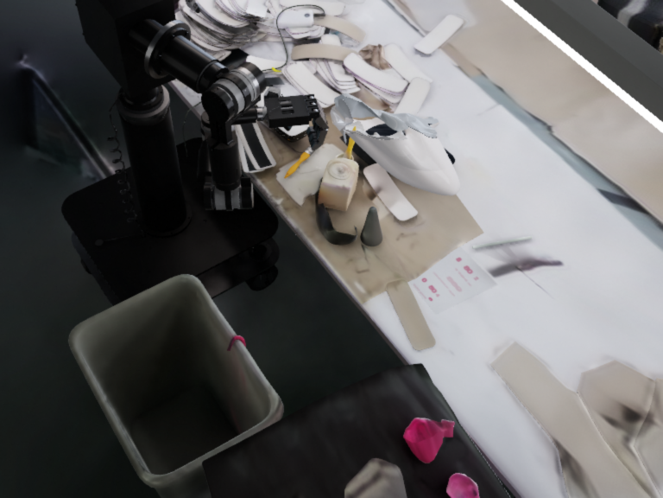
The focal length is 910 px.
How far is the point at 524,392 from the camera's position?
249.6 cm

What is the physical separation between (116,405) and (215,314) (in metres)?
0.55

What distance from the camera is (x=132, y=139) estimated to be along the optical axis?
9.323 ft

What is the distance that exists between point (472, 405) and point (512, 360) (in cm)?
18.6

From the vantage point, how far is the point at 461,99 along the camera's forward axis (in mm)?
3177

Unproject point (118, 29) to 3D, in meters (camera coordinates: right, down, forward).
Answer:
(-0.554, -0.569, 2.377)

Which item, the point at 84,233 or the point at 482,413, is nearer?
the point at 482,413

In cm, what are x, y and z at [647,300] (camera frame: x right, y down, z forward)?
(92.9, 15.1, 269.1)

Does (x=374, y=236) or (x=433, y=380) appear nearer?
(x=433, y=380)

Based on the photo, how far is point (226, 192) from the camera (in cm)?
252.1

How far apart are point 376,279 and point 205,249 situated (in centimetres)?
74.2

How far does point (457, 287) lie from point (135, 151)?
3.592ft

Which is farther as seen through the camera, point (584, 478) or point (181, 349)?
point (181, 349)

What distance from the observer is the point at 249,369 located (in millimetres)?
2717

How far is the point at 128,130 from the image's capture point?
9.237ft

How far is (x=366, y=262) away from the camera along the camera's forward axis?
2749 mm

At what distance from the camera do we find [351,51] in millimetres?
3296

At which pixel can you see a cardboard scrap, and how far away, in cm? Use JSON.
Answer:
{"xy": [568, 424], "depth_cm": 244.2}
